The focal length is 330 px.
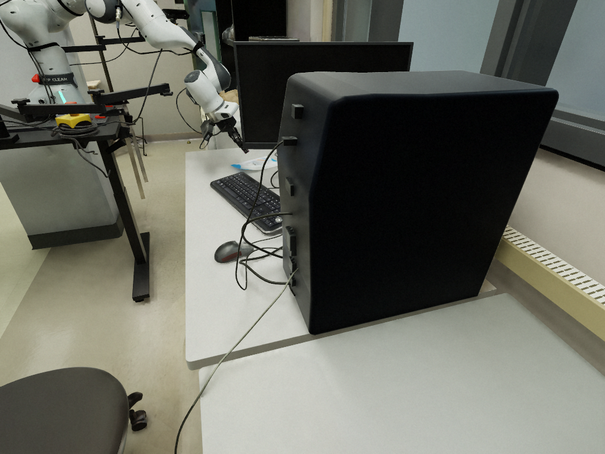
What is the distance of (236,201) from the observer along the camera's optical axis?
47.10 inches

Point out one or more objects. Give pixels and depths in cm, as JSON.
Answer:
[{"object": "desktop computer", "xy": [410, 152], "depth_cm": 53.7}]

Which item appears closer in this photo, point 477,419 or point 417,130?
point 417,130

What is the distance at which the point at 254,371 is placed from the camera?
63.9 centimetres

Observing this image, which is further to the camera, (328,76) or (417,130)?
(328,76)

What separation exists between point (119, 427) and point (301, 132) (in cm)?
78.1

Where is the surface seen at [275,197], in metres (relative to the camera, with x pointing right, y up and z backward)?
(-0.100, 0.106, -1.205)

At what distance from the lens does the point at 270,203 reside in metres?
1.166

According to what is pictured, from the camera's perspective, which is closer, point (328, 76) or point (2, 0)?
point (328, 76)

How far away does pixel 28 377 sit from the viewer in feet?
2.832

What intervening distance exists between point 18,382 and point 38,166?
1.513m

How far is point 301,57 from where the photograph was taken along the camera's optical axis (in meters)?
1.035

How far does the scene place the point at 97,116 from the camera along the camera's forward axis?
139.6cm

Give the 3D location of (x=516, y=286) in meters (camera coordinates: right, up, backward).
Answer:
(0.541, -0.150, -0.839)

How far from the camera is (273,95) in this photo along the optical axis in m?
1.093

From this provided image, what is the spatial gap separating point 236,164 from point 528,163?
3.826ft

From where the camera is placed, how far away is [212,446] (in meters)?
0.527

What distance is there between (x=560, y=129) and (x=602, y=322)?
1.231 ft
